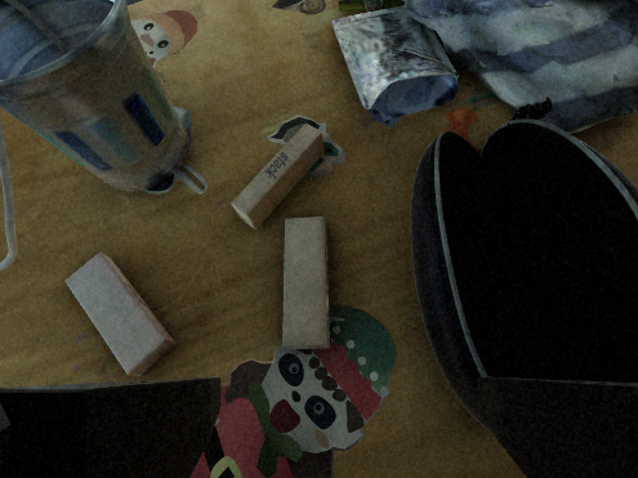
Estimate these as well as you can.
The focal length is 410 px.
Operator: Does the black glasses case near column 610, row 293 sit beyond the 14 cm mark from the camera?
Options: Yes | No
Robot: Yes
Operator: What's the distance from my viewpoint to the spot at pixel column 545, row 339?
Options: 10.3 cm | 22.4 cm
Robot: 22.4 cm
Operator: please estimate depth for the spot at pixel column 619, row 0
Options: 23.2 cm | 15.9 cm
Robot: 23.2 cm
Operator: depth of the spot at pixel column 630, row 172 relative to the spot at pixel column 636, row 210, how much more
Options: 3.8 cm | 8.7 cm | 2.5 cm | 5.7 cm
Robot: 8.7 cm
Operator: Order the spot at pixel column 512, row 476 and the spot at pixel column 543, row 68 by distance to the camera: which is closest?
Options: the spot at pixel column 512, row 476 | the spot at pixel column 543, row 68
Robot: the spot at pixel column 512, row 476
